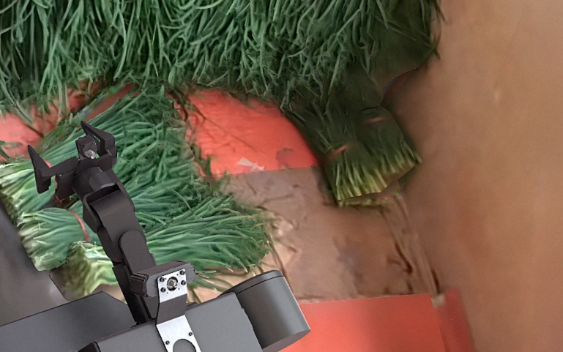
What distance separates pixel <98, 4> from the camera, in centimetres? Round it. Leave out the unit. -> 364
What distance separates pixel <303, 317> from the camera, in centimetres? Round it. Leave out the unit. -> 292
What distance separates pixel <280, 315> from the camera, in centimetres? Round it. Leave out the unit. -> 289
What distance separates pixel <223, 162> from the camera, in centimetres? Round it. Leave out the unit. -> 387
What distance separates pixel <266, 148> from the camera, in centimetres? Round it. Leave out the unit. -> 395
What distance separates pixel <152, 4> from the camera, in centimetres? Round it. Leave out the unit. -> 367
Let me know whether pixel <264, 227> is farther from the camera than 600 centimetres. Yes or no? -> no
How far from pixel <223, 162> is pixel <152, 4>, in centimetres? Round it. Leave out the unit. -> 38
